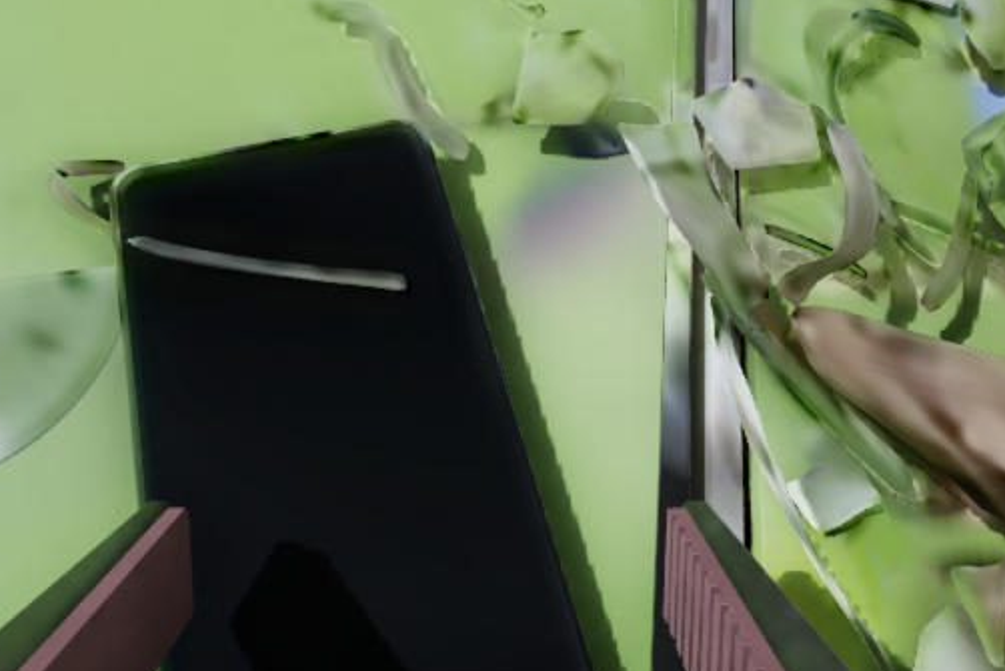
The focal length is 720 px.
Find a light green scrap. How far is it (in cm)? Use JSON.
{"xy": [581, 59], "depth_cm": 19.1}
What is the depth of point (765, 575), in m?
0.098
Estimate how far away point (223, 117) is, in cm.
20.5
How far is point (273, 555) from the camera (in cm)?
14.1
